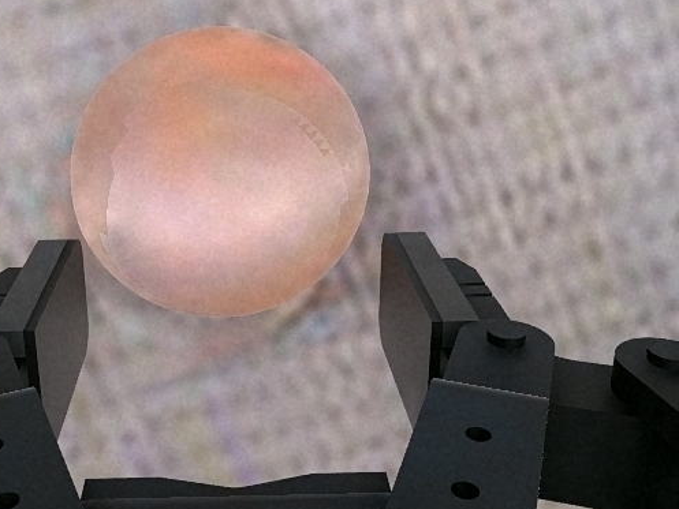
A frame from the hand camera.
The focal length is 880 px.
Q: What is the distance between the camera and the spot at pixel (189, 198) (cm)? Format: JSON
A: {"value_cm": 16.0}
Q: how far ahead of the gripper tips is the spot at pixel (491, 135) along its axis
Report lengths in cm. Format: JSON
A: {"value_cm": 8.0}
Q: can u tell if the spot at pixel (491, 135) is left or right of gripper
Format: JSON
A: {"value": "right"}
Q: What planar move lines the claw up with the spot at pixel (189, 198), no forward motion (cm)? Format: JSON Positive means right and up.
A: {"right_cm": -0.8, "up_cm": 1.4}
